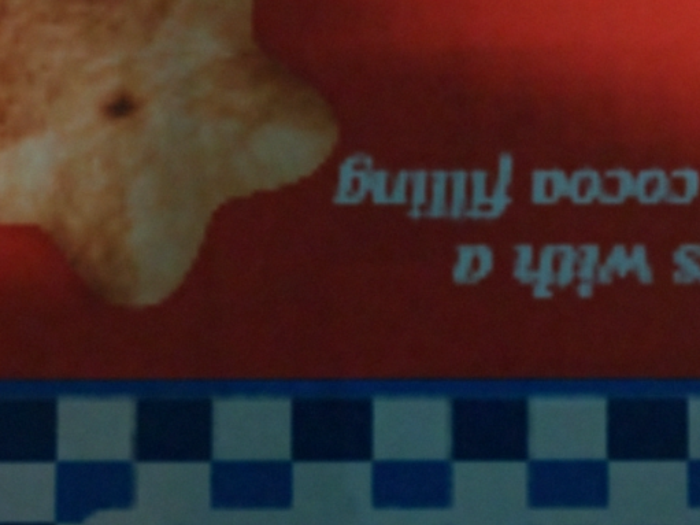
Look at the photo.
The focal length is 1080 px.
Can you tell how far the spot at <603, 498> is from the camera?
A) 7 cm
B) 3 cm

A

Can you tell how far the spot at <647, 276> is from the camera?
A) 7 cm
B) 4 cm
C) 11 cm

A

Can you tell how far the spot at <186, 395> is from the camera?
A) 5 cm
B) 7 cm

B

